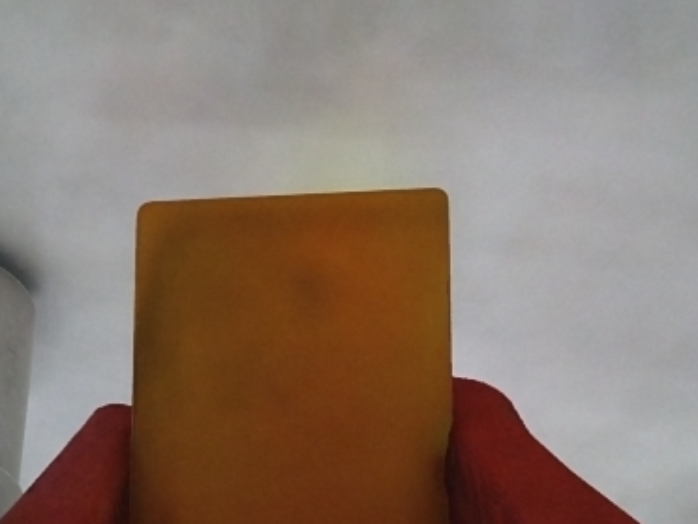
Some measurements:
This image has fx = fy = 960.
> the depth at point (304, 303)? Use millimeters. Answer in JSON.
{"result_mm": 105}
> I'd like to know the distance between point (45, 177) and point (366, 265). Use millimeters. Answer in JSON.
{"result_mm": 116}
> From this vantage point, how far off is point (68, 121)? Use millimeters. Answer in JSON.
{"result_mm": 183}
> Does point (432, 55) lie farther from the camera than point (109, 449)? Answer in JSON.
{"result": true}
